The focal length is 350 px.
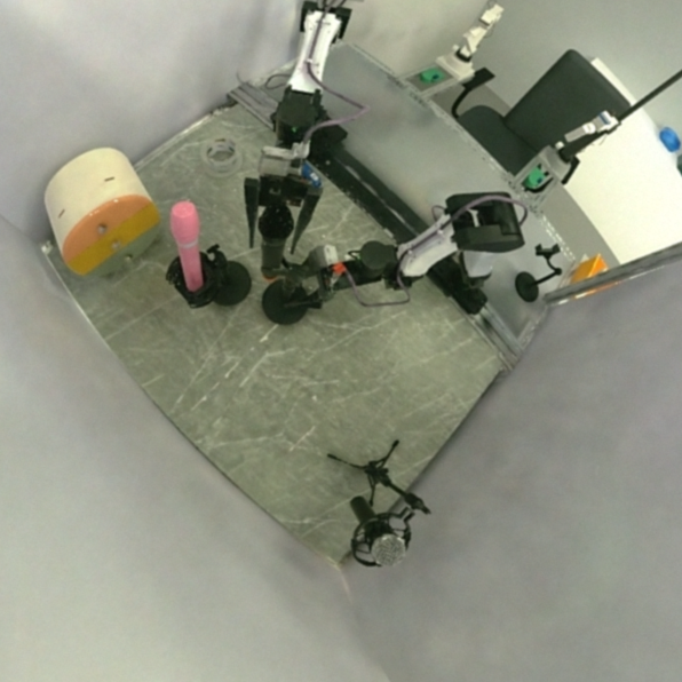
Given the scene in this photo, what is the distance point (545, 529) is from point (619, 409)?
24.4 centimetres

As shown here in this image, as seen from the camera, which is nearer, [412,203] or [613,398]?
[613,398]

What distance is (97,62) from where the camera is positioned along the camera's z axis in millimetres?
453

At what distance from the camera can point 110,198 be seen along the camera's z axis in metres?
0.524

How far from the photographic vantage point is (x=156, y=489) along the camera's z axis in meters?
0.418

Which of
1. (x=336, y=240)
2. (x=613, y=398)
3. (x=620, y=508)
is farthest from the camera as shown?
(x=336, y=240)

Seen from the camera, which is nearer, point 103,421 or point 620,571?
point 620,571

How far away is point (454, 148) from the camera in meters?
1.025

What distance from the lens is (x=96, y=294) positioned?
0.722 meters

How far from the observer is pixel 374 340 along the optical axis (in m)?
0.854

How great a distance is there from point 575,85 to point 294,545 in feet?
6.519

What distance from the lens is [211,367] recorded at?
2.501 feet

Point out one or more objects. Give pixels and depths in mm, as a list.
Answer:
- pink microphone [187,230]: 471 mm
- clear tape roll [225,171]: 810 mm
- black tripod stand [412,498]: 512 mm

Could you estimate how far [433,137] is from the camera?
1.010 meters

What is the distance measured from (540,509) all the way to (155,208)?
920 mm

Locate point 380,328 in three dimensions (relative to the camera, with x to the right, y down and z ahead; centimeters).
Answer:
(9.7, -3.0, 86.1)

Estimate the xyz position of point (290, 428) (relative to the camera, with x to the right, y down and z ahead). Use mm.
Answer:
(-116, 199, 780)

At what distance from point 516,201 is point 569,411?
41.4 cm
